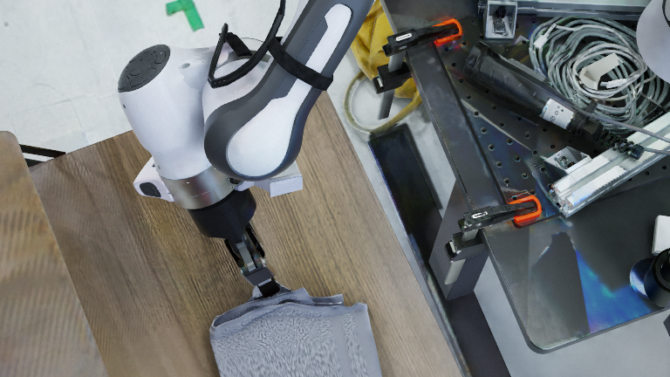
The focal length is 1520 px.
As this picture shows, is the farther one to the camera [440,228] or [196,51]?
[440,228]

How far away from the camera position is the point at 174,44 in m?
2.786

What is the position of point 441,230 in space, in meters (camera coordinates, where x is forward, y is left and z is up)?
(2.453, -0.173, -0.068)

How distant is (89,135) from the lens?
2.710m

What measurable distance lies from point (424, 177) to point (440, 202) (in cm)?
5.5

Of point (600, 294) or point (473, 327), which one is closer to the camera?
point (600, 294)

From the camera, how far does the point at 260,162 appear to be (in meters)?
1.563

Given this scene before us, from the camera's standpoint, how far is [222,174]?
66.25 inches

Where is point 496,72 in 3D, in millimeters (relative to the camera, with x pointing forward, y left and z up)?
(1947, -207, 148)

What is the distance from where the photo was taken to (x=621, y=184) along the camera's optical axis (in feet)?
6.379

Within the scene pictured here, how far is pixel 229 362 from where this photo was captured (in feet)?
5.977

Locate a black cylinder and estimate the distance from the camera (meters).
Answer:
[521, 78], 1.939 meters

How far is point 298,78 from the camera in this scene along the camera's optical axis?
1.529 m

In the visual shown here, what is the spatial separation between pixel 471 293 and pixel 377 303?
2.419ft

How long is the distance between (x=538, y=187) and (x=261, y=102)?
52.6cm

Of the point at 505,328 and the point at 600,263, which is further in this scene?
the point at 505,328

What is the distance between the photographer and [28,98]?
2.730 meters

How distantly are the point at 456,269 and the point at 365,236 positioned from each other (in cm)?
19.5
